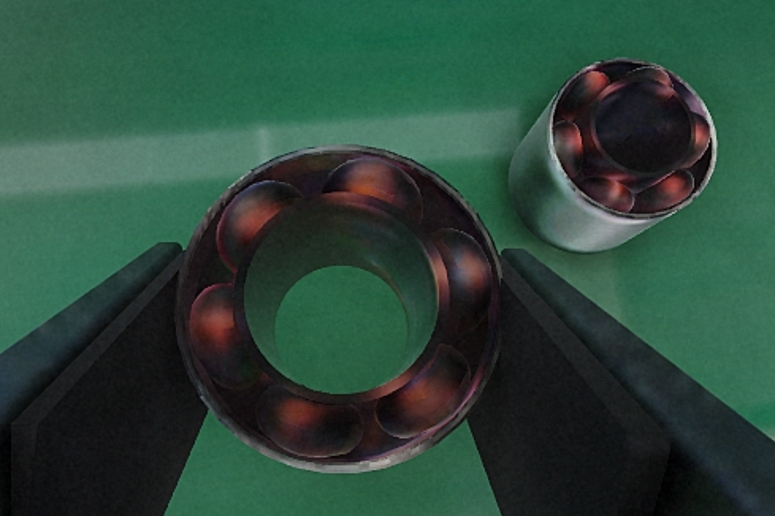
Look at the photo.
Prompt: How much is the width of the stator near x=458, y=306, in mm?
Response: That'd be about 45 millimetres.

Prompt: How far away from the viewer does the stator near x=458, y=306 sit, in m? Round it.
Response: About 0.08 metres from the camera.

